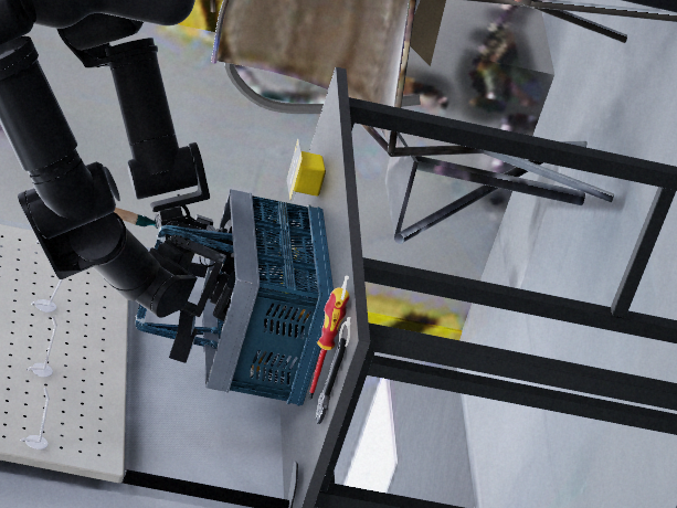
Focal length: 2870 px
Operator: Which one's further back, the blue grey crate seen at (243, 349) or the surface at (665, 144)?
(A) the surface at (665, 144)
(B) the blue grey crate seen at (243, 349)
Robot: A
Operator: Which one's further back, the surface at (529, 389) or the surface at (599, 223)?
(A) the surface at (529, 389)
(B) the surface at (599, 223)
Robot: B
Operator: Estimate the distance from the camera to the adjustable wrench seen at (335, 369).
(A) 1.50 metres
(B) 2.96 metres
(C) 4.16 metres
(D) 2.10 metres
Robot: C
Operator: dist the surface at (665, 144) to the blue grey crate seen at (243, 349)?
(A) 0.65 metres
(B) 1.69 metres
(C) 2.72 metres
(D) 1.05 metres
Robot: B
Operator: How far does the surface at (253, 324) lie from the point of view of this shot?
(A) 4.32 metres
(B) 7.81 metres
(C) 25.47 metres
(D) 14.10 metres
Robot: A
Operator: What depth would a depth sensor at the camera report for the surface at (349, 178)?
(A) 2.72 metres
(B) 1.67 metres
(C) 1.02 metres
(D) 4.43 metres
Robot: D
